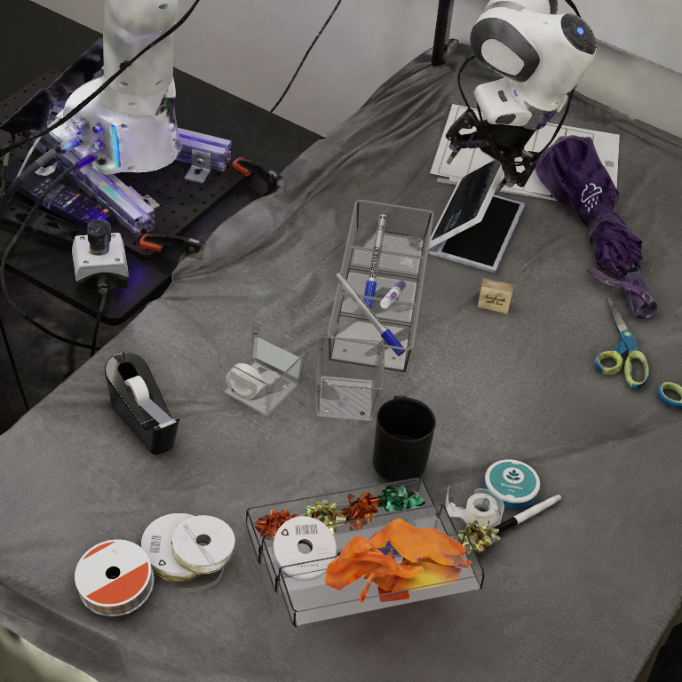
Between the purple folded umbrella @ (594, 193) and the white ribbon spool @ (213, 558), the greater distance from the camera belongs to the purple folded umbrella.
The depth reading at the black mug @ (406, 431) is 2.22 m.
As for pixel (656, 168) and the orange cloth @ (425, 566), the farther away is pixel (656, 168).
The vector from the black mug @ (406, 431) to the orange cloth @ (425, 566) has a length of 0.32 m.
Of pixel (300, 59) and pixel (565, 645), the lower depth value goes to pixel (565, 645).
